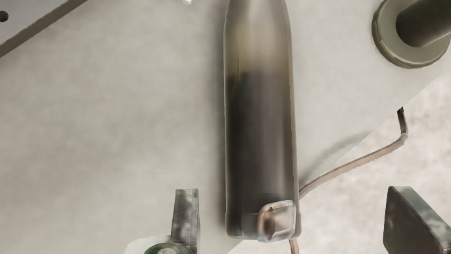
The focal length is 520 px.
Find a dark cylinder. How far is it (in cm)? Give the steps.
Position in the image: (269, 111)
Edges: (224, 114), (295, 113)
Size in pixels = √((295 - 224)² + (114 - 113)²) = 71 px
Actual size ≈ 3.8 cm
Distance = focal length · actual size / size in pixels = 520 · 3.8 / 71 = 27.8 cm
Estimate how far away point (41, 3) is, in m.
0.284
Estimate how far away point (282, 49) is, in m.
0.279
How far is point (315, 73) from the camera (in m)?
0.321
